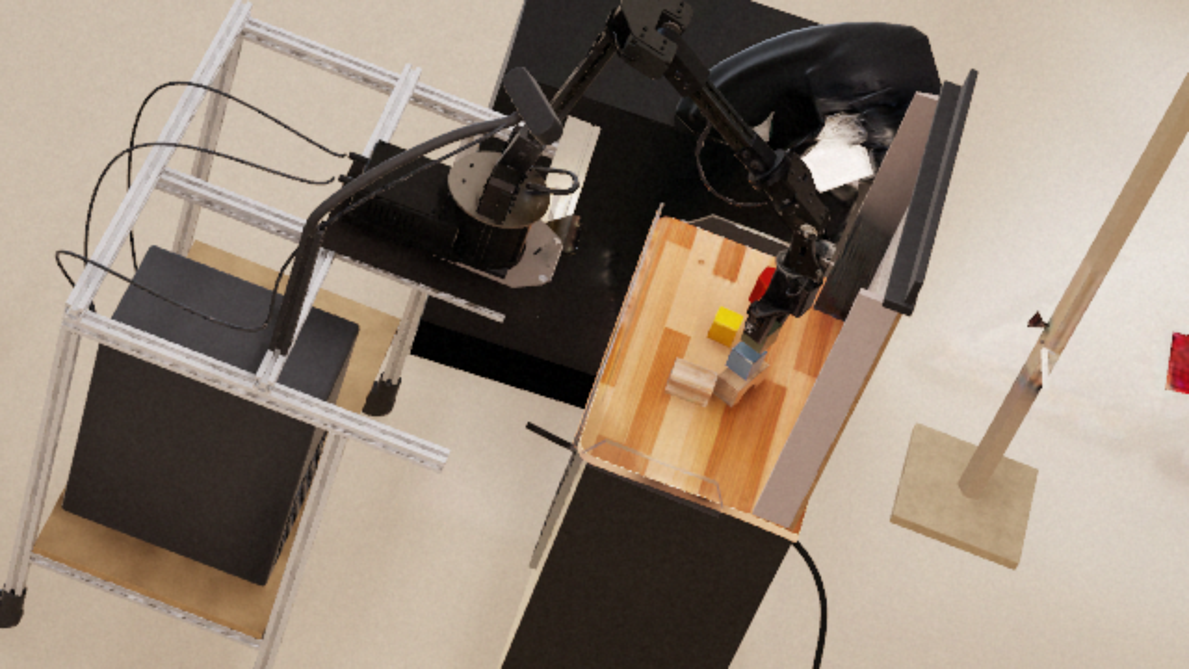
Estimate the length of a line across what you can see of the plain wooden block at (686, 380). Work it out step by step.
Real size ≈ 5.2 cm
Opposite edges: (668, 374), (713, 390)
Apparent size = √((713 - 668)² + (390 - 374)²) = 48 px
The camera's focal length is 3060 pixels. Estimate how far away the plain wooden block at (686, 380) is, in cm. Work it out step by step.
Distance = focal length · real size / apparent size = 3060 · 5.2 / 48 = 331.5 cm
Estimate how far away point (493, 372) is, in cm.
402.2
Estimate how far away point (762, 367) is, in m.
3.372
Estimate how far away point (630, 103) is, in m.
3.686
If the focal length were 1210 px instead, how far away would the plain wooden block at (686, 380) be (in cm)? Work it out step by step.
Distance = focal length · real size / apparent size = 1210 · 5.2 / 48 = 131.1 cm
